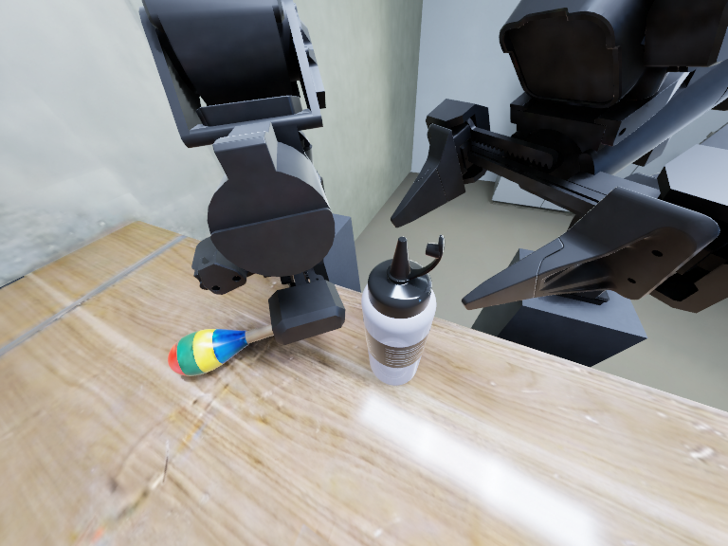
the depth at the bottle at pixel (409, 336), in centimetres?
15.8 centimetres
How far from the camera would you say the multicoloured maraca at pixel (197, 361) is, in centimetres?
25.0 centimetres
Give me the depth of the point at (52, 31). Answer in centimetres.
40.9 centimetres
